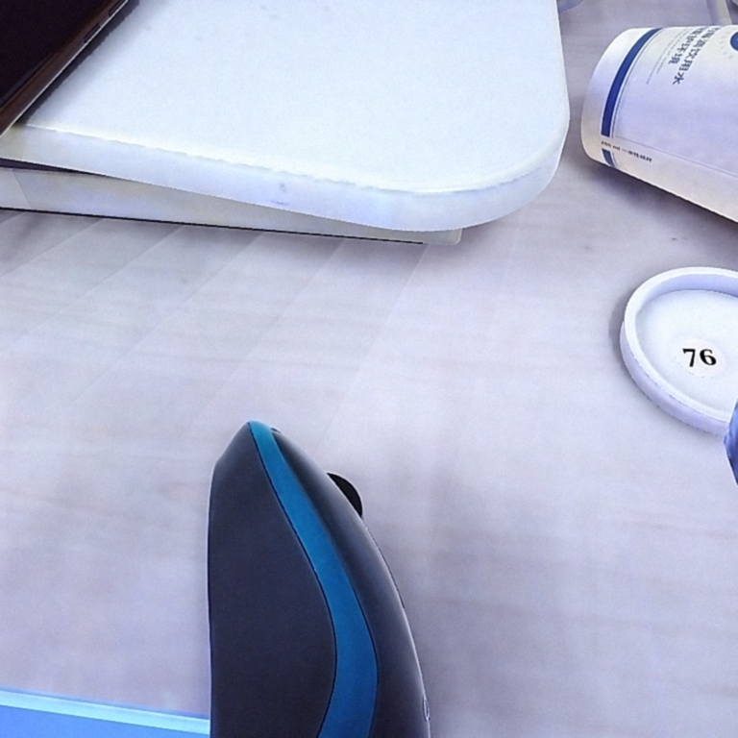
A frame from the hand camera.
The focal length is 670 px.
| the computer mouse at (x=302, y=532) observed depth | 127 mm. |
| the spot at pixel (x=155, y=116) observed depth | 207 mm. |
| the spot at pixel (x=233, y=718) observed depth | 114 mm. |
| the spot at pixel (x=139, y=696) observed depth | 161 mm. |
| the spot at pixel (x=71, y=239) observed depth | 257 mm. |
| the spot at pixel (x=103, y=295) observed depth | 240 mm. |
| the spot at pixel (x=689, y=679) camera distance | 164 mm. |
